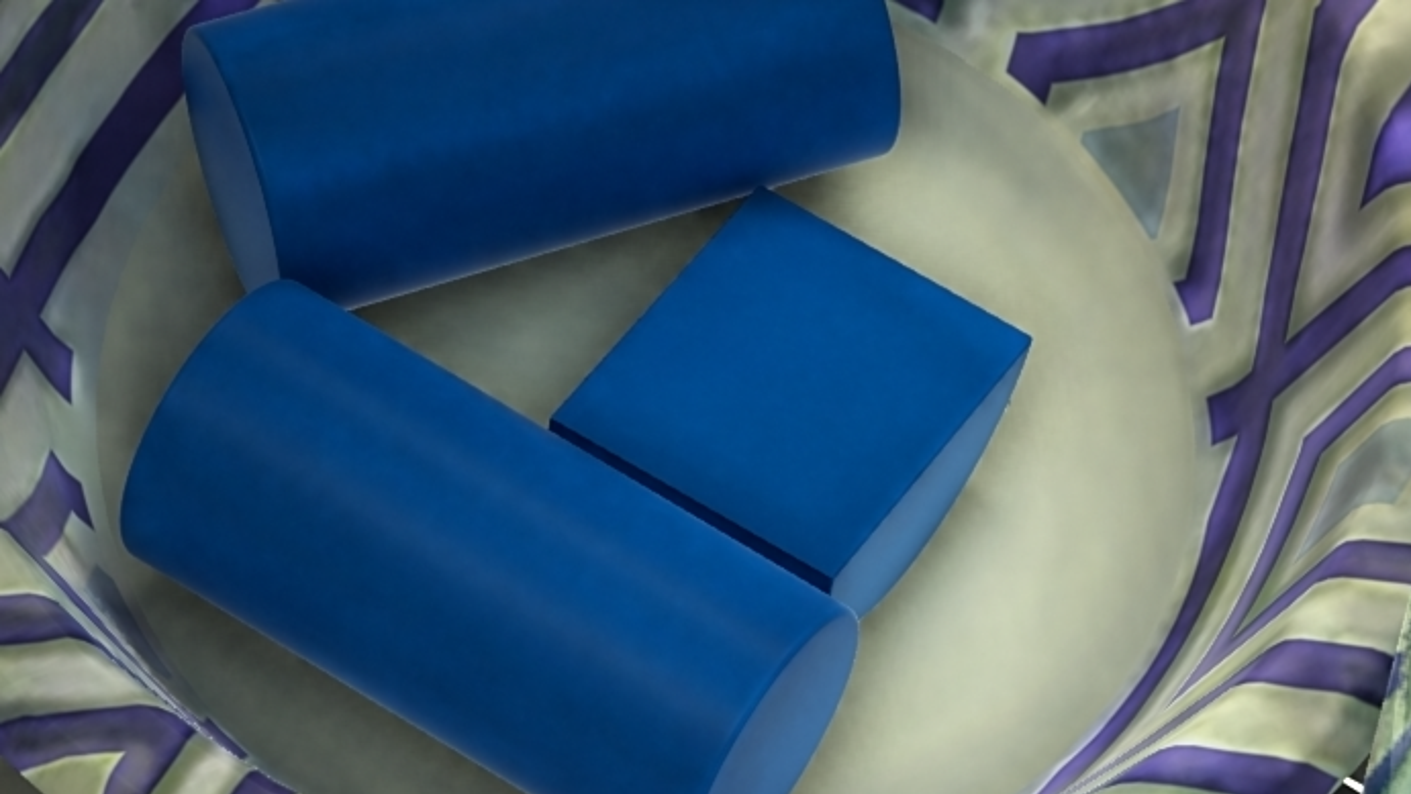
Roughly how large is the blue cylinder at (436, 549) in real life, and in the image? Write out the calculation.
True span ≈ 6.4 cm
Edge pixels: (167, 388), (804, 770)
Span in pixels = √((804 - 167)² + (770 - 388)²) = 743 px
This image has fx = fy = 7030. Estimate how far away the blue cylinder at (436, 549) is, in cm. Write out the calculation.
Depth = focal length · true span / span in pixels = 7030 · 6.4 / 743 = 60.6 cm
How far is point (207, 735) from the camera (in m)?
0.596
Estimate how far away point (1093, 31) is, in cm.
65.3
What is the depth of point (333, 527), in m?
0.604
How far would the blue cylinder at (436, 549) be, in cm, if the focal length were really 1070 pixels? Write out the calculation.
Depth = focal length · true span / span in pixels = 1070 · 6.4 / 743 = 9.2 cm
